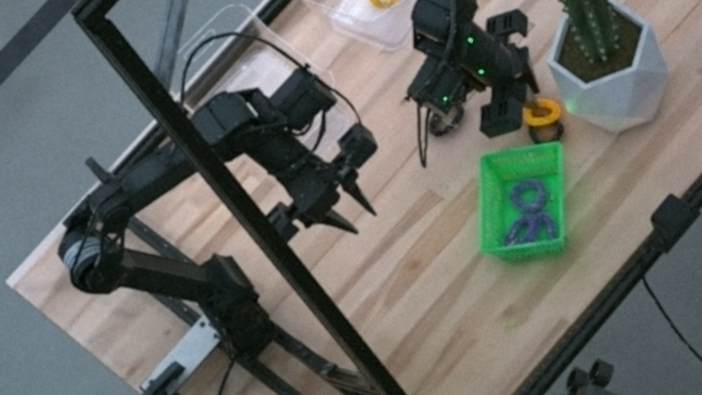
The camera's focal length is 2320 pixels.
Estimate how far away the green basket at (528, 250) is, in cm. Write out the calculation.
Actual span ≈ 15.2 cm
Opposite edges: (521, 147), (521, 258)
Span in pixels = 258 − 147 = 111 px
Distance from the camera = focal length × actual span ÷ span in pixels = 2320 × 15.2 ÷ 111 = 317.7 cm
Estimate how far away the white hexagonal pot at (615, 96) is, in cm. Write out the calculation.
Actual span ≈ 12.9 cm
Opposite edges: (550, 51), (639, 15)
Span in pixels = √((639 − 550)² + (51 − 15)²) = 96 px
Distance from the camera = focal length × actual span ÷ span in pixels = 2320 × 12.9 ÷ 96 = 311.8 cm
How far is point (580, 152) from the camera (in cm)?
320.1
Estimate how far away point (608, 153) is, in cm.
318.5
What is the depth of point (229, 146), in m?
2.869
